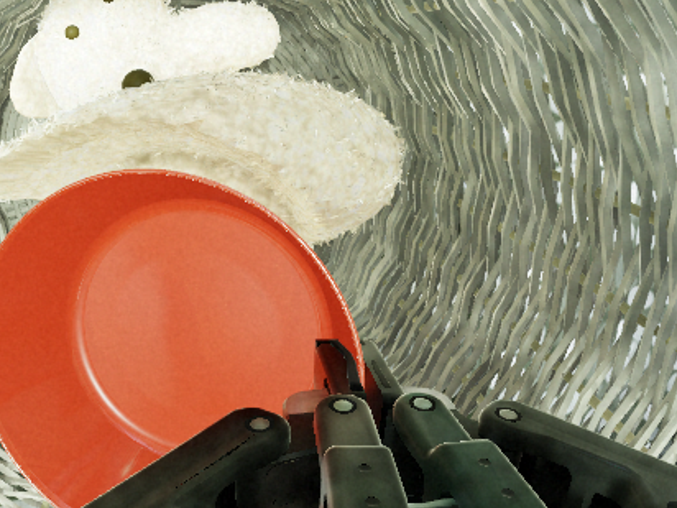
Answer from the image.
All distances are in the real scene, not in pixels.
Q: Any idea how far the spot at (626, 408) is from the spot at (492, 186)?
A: 8.8 cm.
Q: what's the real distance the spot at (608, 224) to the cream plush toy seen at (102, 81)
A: 17.4 cm.
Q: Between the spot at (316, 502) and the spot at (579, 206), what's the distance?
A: 11.0 cm.
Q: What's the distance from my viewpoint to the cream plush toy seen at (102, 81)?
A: 20.0 cm.
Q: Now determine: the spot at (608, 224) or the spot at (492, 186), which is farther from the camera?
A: The spot at (492, 186).
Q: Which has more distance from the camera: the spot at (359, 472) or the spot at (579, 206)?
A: The spot at (579, 206).
